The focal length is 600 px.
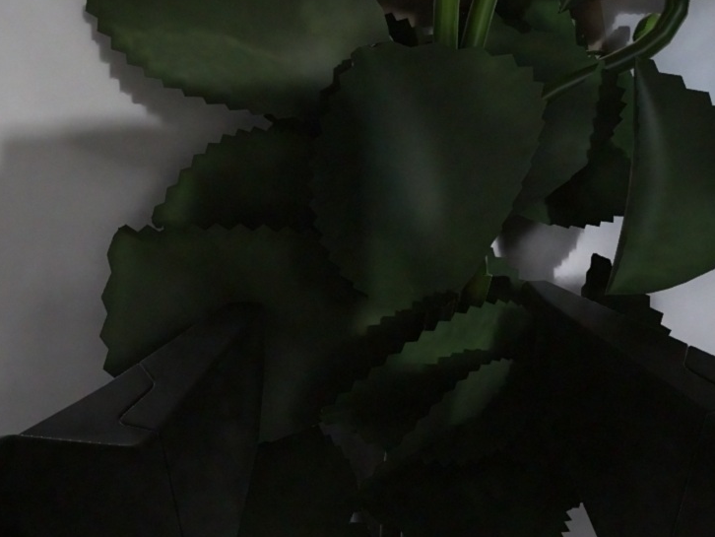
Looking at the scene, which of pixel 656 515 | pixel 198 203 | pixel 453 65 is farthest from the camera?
pixel 198 203

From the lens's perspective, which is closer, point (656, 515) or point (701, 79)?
point (656, 515)

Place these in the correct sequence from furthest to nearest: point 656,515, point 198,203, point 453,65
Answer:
point 198,203 → point 453,65 → point 656,515

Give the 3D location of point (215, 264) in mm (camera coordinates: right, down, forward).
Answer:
(-24, -1, 100)

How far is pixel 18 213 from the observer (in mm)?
134

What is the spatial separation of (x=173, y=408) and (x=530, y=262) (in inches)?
3.78

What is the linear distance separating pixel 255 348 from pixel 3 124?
0.280 ft

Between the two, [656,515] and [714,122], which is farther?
[714,122]

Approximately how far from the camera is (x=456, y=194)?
0.098 m

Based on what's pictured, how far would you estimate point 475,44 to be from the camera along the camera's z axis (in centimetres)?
10.6

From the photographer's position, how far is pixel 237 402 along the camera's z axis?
0.287 ft

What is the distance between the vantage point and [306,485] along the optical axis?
11.4 centimetres

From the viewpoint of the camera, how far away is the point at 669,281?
105mm

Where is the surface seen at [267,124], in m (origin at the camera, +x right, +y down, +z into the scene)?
(-0.020, -0.033, 0.135)

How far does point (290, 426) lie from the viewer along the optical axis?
101 mm

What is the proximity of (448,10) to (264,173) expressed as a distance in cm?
4.5

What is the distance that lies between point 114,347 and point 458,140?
0.212 ft

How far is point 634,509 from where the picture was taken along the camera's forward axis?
0.077 metres

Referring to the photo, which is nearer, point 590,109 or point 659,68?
point 590,109

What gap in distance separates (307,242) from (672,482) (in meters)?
0.059

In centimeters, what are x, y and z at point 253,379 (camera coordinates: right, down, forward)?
(-1.7, 1.8, 9.5)

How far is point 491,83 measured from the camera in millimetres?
94

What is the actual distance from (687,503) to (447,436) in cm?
3.4
